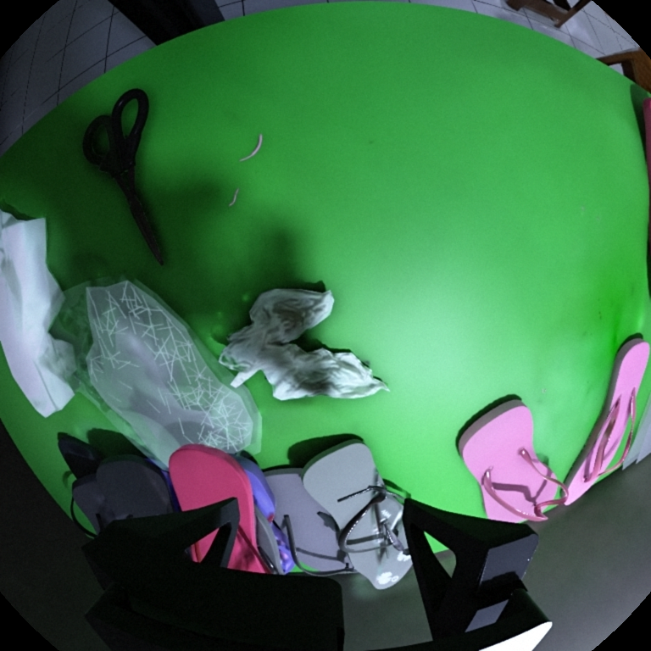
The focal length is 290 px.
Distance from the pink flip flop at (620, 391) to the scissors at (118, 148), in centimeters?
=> Close to 51.0cm.
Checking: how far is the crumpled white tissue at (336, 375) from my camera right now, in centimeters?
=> 17.7cm.
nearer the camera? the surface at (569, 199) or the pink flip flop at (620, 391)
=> Pretty sure it's the surface at (569, 199).
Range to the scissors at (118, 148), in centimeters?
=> Somewhere near 13.3cm.
